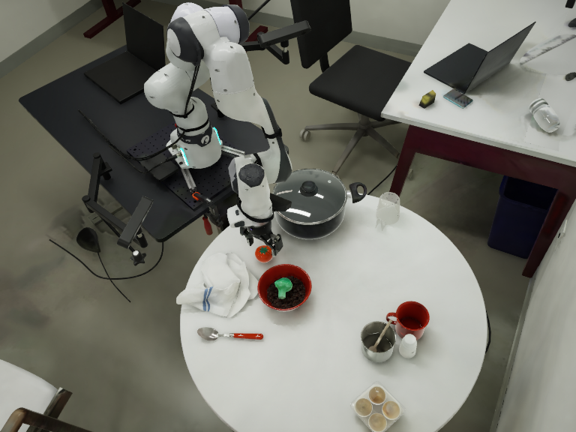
1. Range to the surface at (x=307, y=140)? Use centimeters. Roughly is fine. Answer in a sentence.
The camera is separated from the surface at (x=307, y=140) by 313 cm.
2. The white towel at (x=225, y=298) — depth? Use centimeters. Roughly is fine. Answer in a sentence.
From the lens, the white towel at (x=225, y=298) is about 153 cm away.
3. Need the camera-distance difference: the swivel chair at (x=361, y=86) minus the black pot at (x=307, y=233). Use centimeters. Roughly is fine. Answer in a sentence.
The range offset of the swivel chair at (x=361, y=86) beyond the black pot at (x=307, y=233) is 100 cm.
4. Is the surface at (x=271, y=332) nearer to the camera than the surface at (x=31, y=258), or the other way round? Answer in a sentence.
The surface at (x=31, y=258) and the surface at (x=271, y=332) differ in depth, and the closer of them is the surface at (x=271, y=332).
5. Where along the depth axis is the surface at (x=37, y=213), counting from the camera? Use centimeters. Roughly is fine. Answer in a sentence.
Seen from the camera, the surface at (x=37, y=213) lies at a depth of 289 cm.
